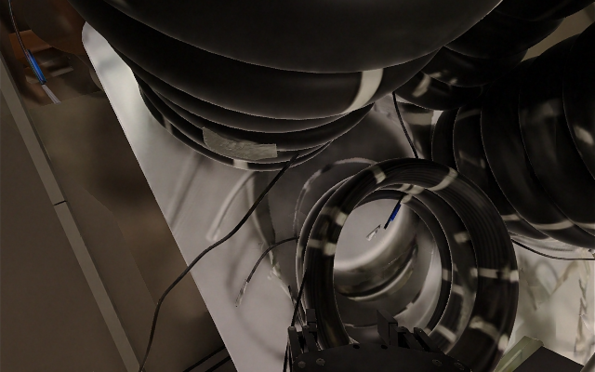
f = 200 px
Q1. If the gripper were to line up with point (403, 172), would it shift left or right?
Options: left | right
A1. right

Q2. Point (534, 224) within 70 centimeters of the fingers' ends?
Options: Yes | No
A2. Yes

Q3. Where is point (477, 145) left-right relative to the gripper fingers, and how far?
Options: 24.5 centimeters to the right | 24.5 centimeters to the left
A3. 24.5 centimeters to the right

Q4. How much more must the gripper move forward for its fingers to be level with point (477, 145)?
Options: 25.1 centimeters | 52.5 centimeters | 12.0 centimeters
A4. 12.0 centimeters

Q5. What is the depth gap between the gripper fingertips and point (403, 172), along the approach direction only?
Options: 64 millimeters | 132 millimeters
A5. 64 millimeters

